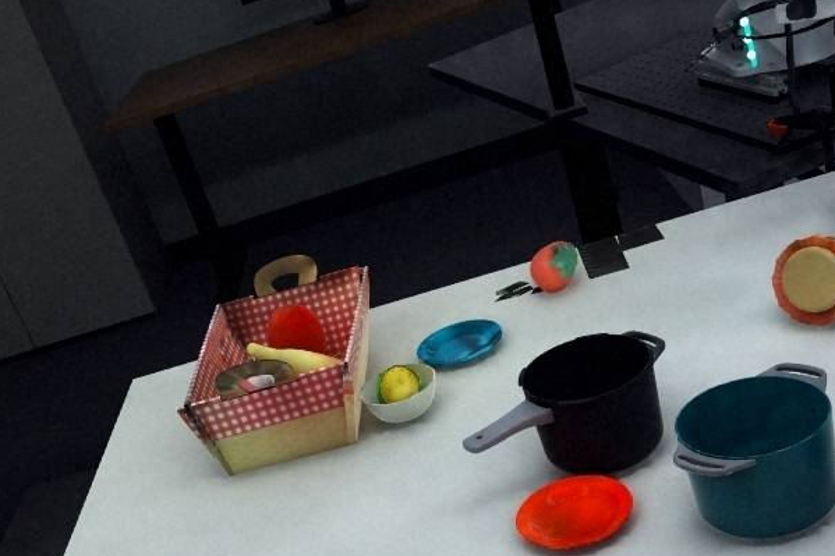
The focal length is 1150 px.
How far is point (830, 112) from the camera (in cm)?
142.2
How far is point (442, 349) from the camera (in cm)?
131.0
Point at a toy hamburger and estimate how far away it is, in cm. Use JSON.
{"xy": [800, 289], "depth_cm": 109.2}
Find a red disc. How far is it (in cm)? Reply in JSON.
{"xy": [569, 519], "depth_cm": 95.6}
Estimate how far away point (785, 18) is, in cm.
117.6
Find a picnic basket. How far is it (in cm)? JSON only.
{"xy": [335, 413], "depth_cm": 116.4}
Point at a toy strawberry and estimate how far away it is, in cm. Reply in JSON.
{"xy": [562, 255], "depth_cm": 134.0}
